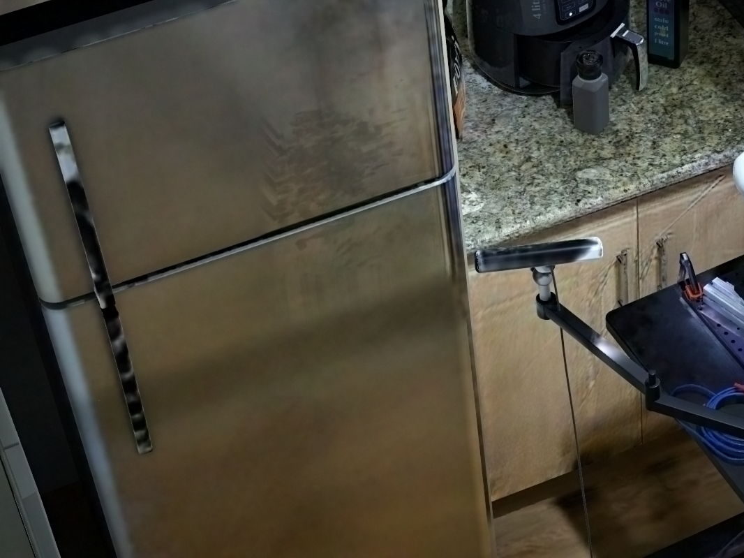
object width the small grey bottle at (592, 114): 0.07 m.
range to the small grey bottle at (592, 114): 4.13 m.
